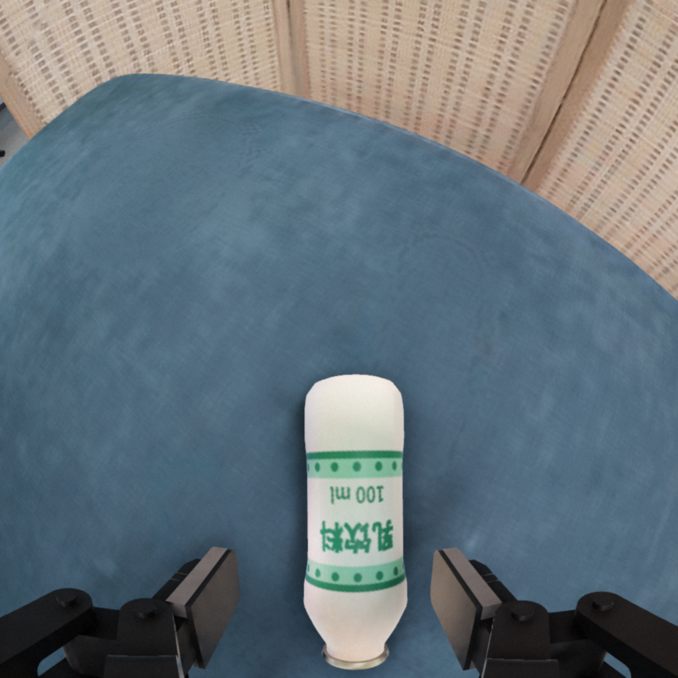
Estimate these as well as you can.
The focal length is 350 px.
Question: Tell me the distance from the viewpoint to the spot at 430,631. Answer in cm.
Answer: Roughly 11.0 centimetres

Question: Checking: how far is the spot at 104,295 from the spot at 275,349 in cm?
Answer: Roughly 11.6 centimetres

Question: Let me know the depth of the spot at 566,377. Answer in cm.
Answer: Roughly 15.4 centimetres

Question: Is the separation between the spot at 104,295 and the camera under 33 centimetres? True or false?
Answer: True

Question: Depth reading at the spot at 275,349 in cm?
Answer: Roughly 16.1 centimetres

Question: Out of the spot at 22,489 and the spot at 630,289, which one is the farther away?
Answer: The spot at 630,289

